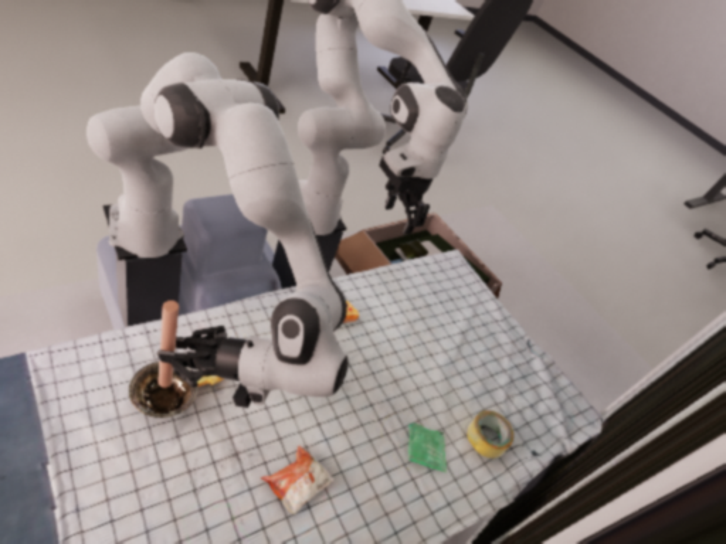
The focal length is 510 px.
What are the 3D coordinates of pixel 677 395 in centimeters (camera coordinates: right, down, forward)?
(59.9, 23.7, 97.6)

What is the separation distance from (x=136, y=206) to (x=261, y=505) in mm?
734

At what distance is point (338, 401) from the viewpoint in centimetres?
119.6

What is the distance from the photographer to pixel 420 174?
1.104m

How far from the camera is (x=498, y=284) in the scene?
2028mm

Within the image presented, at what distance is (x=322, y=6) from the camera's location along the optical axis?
1.222 m

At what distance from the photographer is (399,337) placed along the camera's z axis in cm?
138.8

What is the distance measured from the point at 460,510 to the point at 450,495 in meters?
0.036

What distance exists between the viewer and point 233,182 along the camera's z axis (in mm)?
819

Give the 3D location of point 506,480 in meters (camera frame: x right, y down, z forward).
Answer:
(0.332, 0.483, 1.180)

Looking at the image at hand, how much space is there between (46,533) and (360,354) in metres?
0.730

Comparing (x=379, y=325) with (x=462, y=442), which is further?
(x=379, y=325)

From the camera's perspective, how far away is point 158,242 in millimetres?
1306

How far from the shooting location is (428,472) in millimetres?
1136

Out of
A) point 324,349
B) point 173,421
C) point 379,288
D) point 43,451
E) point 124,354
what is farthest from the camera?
point 379,288

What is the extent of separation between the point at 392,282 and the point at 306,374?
72.1 centimetres

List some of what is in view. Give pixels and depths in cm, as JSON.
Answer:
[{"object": "yellow tape roll", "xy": [482, 441], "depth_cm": 118.4}, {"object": "crumpled wrapper", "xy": [309, 483], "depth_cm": 101.6}, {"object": "green packet", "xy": [430, 456], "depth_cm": 115.2}, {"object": "wooden stick", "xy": [170, 309], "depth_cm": 86.7}]

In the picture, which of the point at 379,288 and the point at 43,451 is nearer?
the point at 43,451
